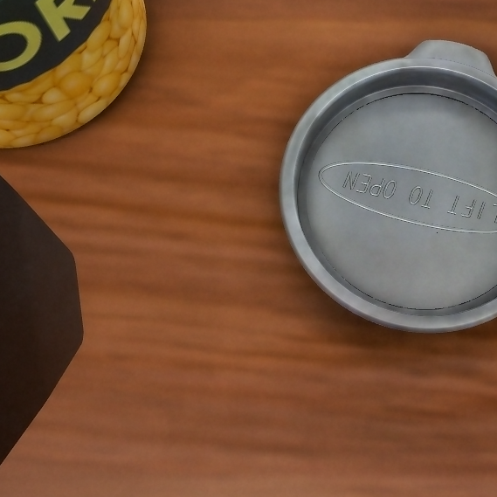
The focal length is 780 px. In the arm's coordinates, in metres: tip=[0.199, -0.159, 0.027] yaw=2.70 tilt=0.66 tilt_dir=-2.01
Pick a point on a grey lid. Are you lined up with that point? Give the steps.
Grey lid: pixel (472, 231)
Spot straight below the gripper: (357, 374)
Offset right in the image ≈ 0.027 m
Offset up in the image ≈ 0.033 m
Image right, in the arm's axes = (cos(yaw), sin(yaw)) = (cos(2.70), sin(2.70)) = (-0.904, 0.427)
Image up, in the arm's axes = (-sin(yaw), cos(yaw)) = (-0.427, -0.904)
Move = offset right × image right + offset up × image up = 0.027 × (-0.904, 0.427) + 0.033 × (-0.427, -0.904) = (-0.038, -0.018) m
New position = tip + move = (0.199, -0.159) + (-0.038, -0.018) = (0.161, -0.177) m
Length of the move = √((-0.038)² + (-0.018)²) = 0.042 m
Lined up (within 0.02 m)? 0.042 ≥ 0.02, so no
